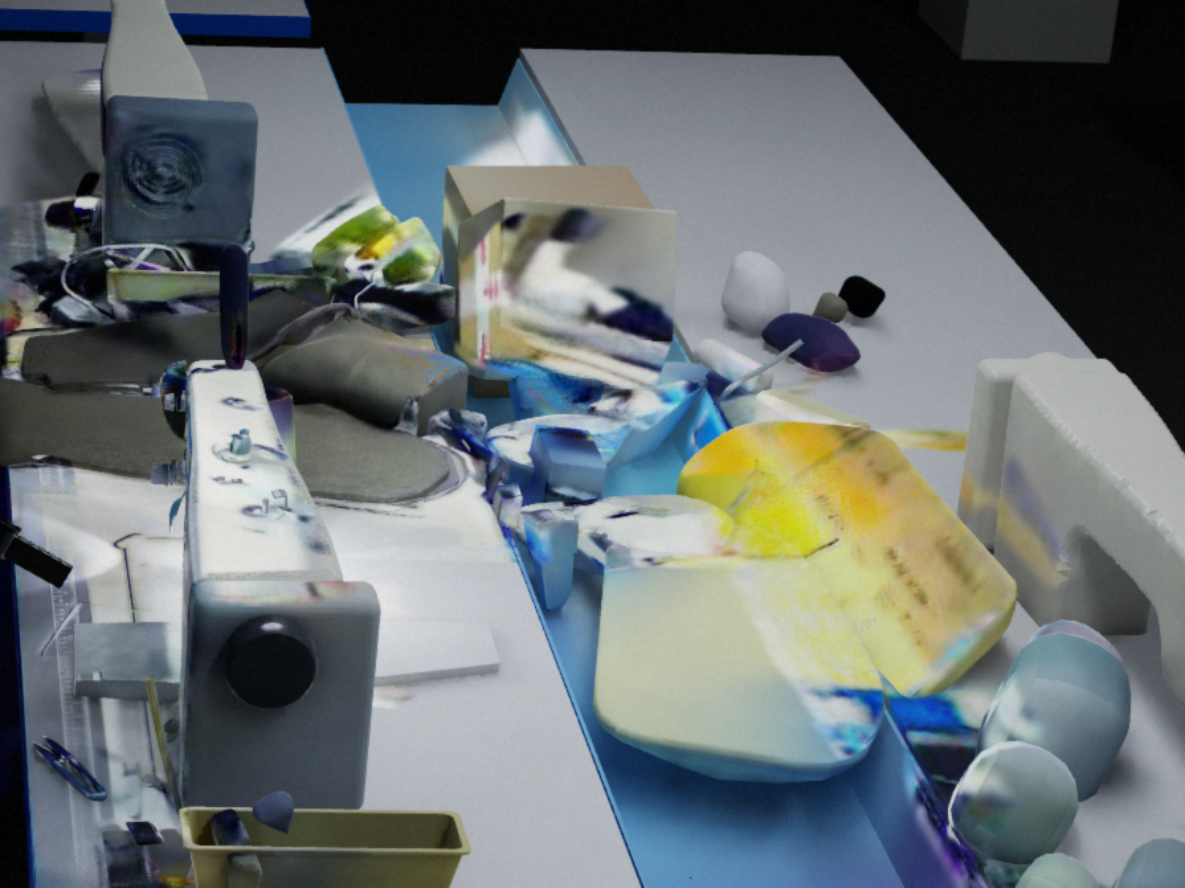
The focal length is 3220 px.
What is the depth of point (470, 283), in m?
4.033
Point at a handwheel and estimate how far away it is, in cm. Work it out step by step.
Pixel: (258, 653)
Endpoints: (223, 671), (316, 652)
Span in pixels = sqrt((316 - 223)**2 + (671 - 652)**2) = 95 px
Real span ~ 8.3 cm
Depth = focal length * real span / span in pixels = 3220 * 8.3 / 95 = 281.3 cm
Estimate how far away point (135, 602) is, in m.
3.373
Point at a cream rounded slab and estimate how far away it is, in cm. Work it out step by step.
Pixel: (755, 609)
Endpoints: (598, 641), (874, 664)
Span in pixels = sqrt((874 - 598)**2 + (664 - 641)**2) = 277 px
Real span ~ 29.2 cm
Depth = focal length * real span / span in pixels = 3220 * 29.2 / 277 = 339.4 cm
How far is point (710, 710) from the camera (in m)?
3.270
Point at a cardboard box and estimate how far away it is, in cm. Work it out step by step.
Pixel: (522, 274)
Endpoints: (457, 285), (673, 300)
Span in pixels = sqrt((673 - 457)**2 + (300 - 285)**2) = 217 px
Real span ~ 28.4 cm
Depth = focal length * real span / span in pixels = 3220 * 28.4 / 217 = 421.4 cm
